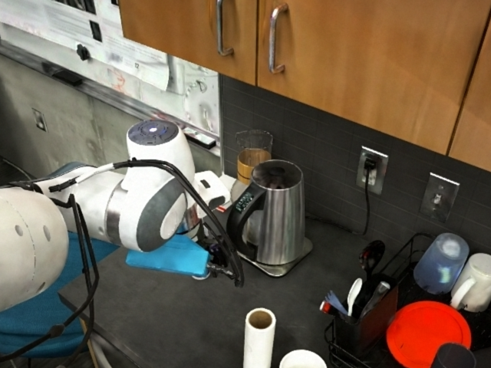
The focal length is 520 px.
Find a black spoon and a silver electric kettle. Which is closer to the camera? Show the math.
Black spoon: at (377, 246), depth ≈ 100.6 cm
Silver electric kettle: at (282, 195), depth ≈ 113.9 cm
Depths: 100.6 < 113.9
Closer to the camera: black spoon
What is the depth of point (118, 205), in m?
0.671
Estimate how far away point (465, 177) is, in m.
1.081
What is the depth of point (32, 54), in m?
2.251
